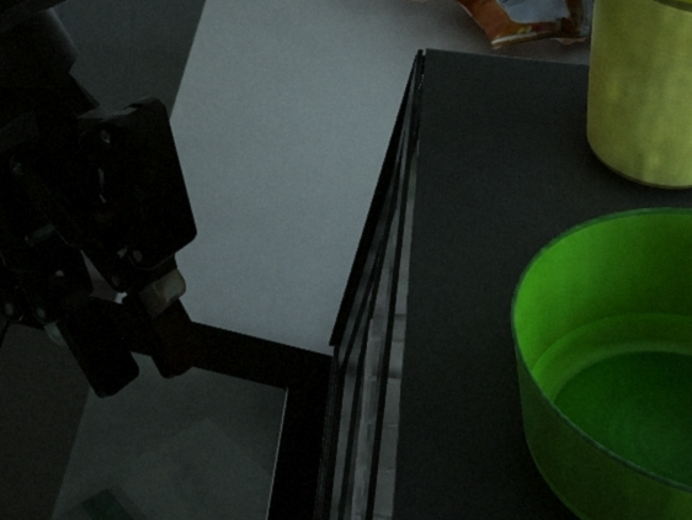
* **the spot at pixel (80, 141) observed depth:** 53.7 cm
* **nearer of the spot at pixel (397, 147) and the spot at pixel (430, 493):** the spot at pixel (430, 493)
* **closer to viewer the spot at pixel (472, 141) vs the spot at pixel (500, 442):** the spot at pixel (500, 442)
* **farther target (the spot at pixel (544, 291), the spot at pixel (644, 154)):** the spot at pixel (644, 154)
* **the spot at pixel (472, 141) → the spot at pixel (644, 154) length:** 6.7 cm
